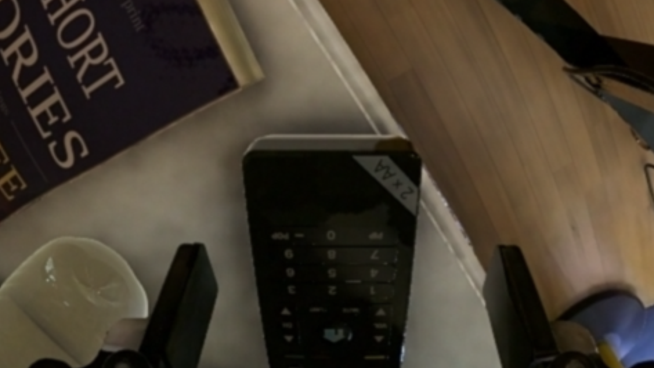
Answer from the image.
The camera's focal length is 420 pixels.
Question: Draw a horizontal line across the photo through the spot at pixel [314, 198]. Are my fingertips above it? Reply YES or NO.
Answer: NO.

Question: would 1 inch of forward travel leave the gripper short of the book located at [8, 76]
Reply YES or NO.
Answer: NO.

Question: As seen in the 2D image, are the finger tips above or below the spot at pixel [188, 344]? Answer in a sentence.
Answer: In the 2D image, the finger tips are above the spot at pixel [188, 344].

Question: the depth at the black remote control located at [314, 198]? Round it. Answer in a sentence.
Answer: In camera coordinates, the black remote control located at [314, 198] has a depth of 5 inches.

